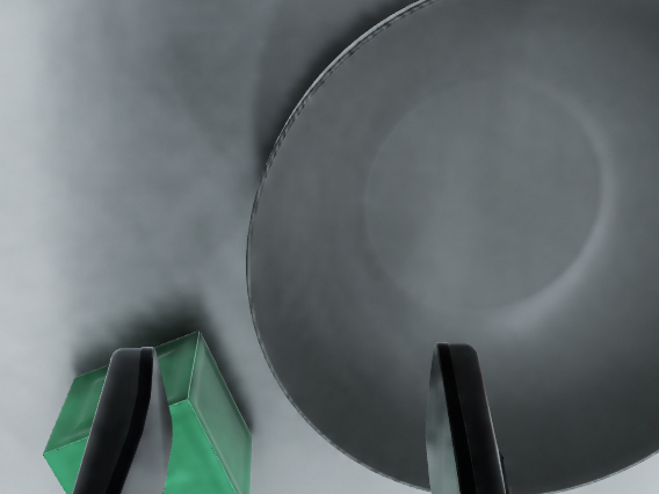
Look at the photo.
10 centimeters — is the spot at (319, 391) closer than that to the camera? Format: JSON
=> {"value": false}
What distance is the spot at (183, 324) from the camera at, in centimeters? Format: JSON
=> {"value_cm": 34.0}
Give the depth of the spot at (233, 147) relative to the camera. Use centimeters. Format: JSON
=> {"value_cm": 31.7}
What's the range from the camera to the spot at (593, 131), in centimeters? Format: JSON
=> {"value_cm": 31.9}
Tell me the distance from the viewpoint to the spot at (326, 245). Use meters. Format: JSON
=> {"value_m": 0.319}
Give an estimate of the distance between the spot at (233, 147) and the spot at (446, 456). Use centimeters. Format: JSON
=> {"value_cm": 21.1}
